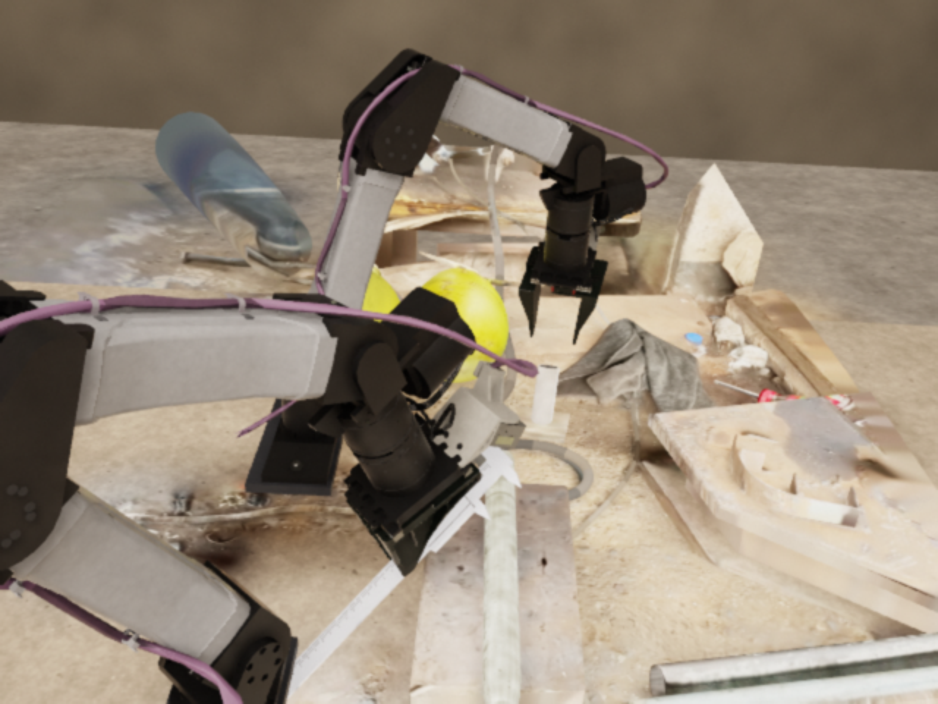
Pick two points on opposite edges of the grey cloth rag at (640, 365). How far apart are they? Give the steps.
Real span: about 18.5 cm
Opposite edges: (580, 359), (698, 372)
Span in pixels = sqrt((698 - 580)^2 + (372 - 359)^2) = 119 px
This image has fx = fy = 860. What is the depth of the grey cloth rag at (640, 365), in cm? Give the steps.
Distance = focal length * real span / span in pixels = 860 * 18.5 / 119 = 133.7 cm
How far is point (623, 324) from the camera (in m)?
1.400
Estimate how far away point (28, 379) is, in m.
0.397
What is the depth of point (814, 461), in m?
1.040
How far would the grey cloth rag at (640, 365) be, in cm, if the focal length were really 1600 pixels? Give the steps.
Distance = focal length * real span / span in pixels = 1600 * 18.5 / 119 = 248.7 cm
